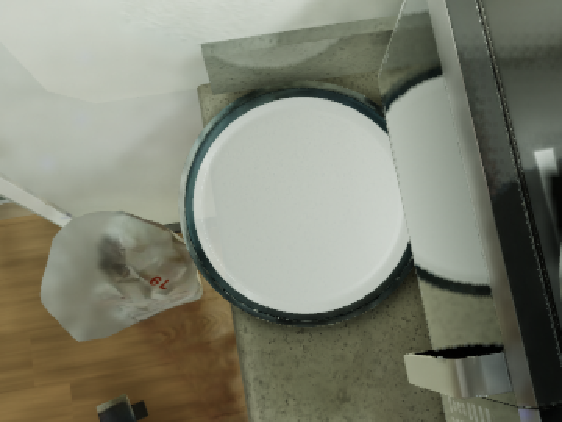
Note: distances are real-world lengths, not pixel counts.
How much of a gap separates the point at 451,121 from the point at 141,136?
55.6 centimetres

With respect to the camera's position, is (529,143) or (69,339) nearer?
(529,143)

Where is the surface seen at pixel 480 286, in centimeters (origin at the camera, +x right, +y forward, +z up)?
(16.3, 44.7, -6.2)

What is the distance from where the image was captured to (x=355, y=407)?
2.131 feet

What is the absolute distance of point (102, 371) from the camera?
4.879ft

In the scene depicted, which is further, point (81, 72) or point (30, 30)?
point (81, 72)

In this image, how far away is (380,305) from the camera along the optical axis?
2.224 feet

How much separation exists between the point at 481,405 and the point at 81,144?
2.246ft

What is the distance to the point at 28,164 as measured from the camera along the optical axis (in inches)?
36.33

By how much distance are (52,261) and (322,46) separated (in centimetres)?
86.0

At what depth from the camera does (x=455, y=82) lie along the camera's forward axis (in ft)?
1.479

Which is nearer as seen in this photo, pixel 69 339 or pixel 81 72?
pixel 81 72

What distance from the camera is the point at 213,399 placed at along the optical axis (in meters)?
1.469

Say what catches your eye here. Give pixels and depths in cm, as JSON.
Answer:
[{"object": "white plastic bag", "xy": [111, 266], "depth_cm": 126.9}]

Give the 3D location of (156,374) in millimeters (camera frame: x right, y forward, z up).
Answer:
(-335, 1485, -444)

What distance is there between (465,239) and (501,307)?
2.81 inches

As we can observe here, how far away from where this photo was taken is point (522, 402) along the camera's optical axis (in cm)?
39.8

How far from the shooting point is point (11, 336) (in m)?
1.509
